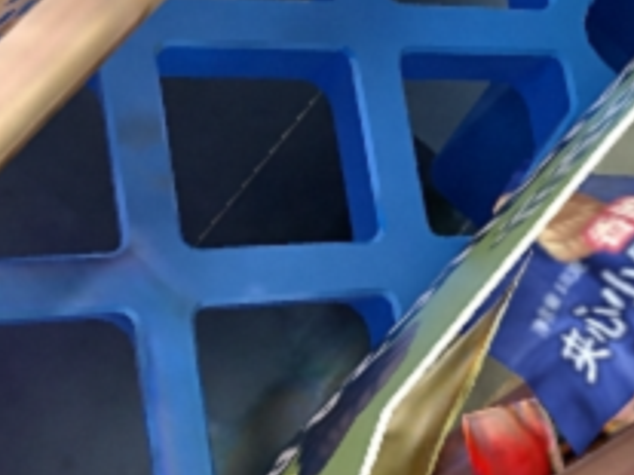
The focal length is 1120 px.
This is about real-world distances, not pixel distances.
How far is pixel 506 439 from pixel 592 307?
0.047 meters

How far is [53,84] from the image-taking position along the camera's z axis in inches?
7.81

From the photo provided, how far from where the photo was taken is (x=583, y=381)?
257mm

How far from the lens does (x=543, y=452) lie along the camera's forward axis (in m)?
0.243

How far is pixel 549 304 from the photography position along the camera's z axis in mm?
275

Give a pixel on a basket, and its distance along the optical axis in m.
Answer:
[75,19], 0.203 m

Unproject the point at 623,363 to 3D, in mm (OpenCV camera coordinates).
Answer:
(71, 29, 258)

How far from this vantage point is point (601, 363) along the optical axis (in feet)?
0.850

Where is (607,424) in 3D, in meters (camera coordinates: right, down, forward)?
(0.068, 0.044, 0.258)

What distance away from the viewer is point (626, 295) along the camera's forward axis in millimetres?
271

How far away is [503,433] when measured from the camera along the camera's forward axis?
0.244m

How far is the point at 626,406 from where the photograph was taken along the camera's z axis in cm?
26.1
